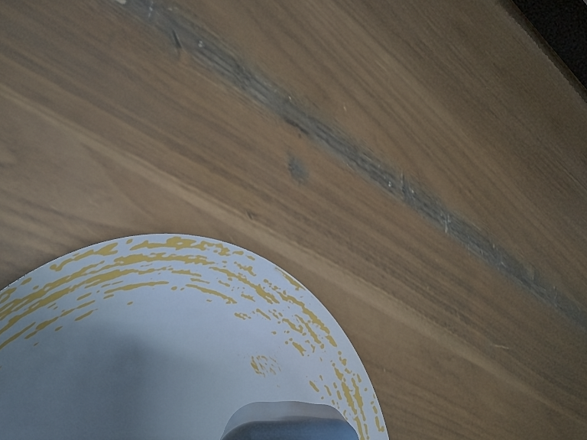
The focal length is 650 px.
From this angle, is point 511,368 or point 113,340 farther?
point 511,368

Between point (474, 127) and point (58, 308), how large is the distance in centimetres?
37.1

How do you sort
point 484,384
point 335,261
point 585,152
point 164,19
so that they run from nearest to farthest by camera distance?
point 164,19 → point 335,261 → point 484,384 → point 585,152

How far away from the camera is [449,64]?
19.88 inches

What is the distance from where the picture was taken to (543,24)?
2.128 ft

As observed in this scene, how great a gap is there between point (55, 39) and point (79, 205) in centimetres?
7.3

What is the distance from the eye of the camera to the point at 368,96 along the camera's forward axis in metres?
0.423

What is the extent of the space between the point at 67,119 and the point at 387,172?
218 mm

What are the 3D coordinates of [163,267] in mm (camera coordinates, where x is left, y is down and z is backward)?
(56, 21, -278)

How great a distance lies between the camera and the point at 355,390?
343mm

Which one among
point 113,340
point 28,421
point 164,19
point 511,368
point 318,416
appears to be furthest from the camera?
point 511,368

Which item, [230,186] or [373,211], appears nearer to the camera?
[230,186]

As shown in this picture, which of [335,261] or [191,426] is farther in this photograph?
[335,261]

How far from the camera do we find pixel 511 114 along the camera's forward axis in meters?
0.564

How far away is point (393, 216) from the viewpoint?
41.8cm

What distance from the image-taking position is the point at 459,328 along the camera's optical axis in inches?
17.56

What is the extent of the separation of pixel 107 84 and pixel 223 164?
2.75 inches

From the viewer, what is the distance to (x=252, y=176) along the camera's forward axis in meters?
0.339

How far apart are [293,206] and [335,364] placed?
0.088 metres

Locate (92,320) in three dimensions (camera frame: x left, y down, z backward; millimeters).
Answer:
(81, 41, -258)

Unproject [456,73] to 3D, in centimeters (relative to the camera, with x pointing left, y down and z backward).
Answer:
(-12.8, -11.5, -51.0)

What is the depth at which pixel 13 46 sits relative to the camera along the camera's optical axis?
0.260 metres

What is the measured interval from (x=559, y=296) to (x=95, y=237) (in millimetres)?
430
